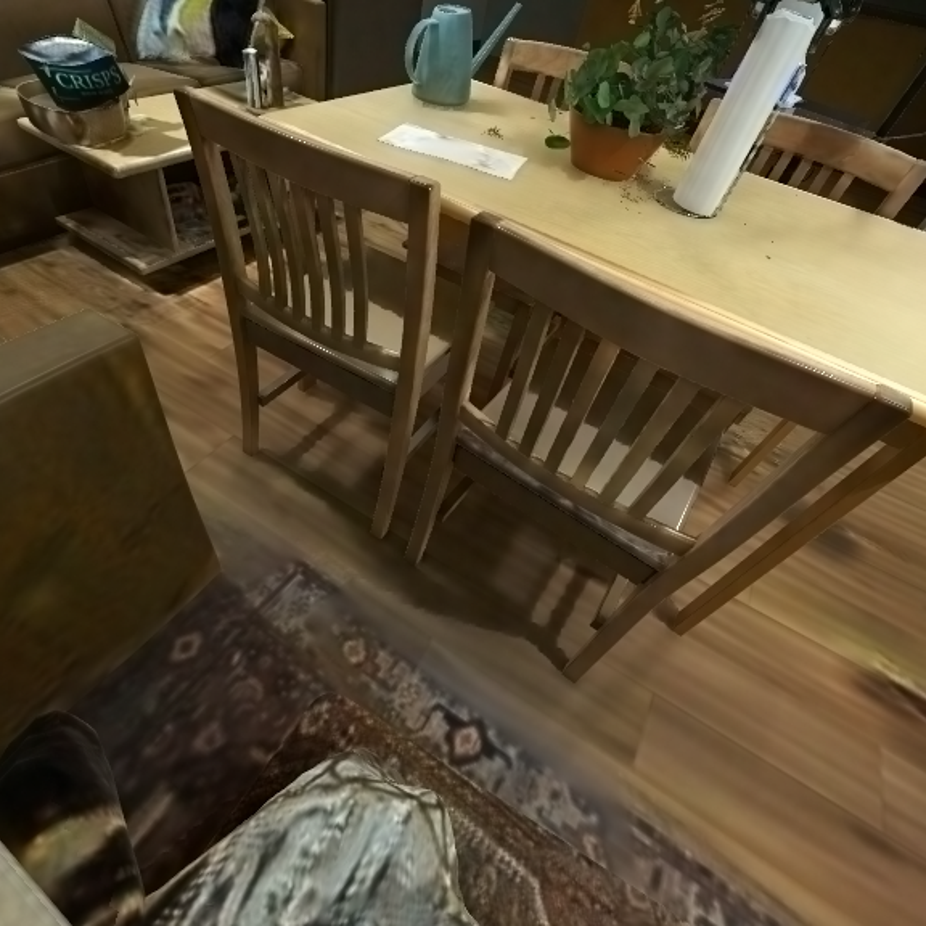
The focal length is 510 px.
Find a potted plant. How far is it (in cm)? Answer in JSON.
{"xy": [621, 140], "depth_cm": 95.2}
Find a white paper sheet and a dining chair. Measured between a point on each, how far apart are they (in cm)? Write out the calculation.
White paper sheet: pixel (420, 137), depth ≈ 105.0 cm
Dining chair: pixel (356, 315), depth ≈ 87.3 cm
Offset across the image ≈ 43.6 cm
Depth offset = 105.0 − 87.3 = 17.7 cm
Straight-line distance = √(offset across the image² + depth offset²) = √(43.6² + 17.7²) = 47.1 cm
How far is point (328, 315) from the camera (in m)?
1.10
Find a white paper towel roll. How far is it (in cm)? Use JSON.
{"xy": [709, 163], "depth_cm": 90.4}
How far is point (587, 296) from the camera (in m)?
0.54
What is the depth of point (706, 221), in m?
0.96
